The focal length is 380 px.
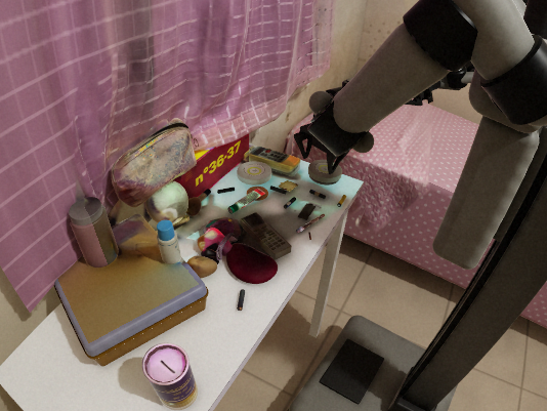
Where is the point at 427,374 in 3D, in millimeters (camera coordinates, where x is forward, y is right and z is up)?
(846, 401, -429)

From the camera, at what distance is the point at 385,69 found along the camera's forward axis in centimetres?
40.1

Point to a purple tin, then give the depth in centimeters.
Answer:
(179, 391), 47.7 centimeters

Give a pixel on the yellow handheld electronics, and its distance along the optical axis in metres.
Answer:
[285,162], 1.010 metres

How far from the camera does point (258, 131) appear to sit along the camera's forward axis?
1328mm

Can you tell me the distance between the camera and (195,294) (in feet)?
2.030

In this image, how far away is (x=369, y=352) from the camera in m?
1.176

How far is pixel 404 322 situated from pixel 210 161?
1120 millimetres

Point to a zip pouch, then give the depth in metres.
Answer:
(176, 159), 0.757 metres

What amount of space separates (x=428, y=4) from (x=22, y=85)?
0.529 m

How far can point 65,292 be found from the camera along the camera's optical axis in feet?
1.955

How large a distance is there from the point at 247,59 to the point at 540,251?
0.826m

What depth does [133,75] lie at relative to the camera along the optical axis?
2.187 feet

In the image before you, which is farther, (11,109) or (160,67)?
(160,67)

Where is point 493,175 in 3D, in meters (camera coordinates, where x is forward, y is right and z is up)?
(0.494, 0.324, 0.052)

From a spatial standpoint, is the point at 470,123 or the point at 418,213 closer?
the point at 418,213

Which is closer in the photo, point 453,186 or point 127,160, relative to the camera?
point 127,160

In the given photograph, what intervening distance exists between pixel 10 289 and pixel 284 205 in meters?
0.638

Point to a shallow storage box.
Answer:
(124, 344)

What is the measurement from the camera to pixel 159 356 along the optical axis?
19.42 inches

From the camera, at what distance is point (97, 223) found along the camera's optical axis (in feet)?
1.960
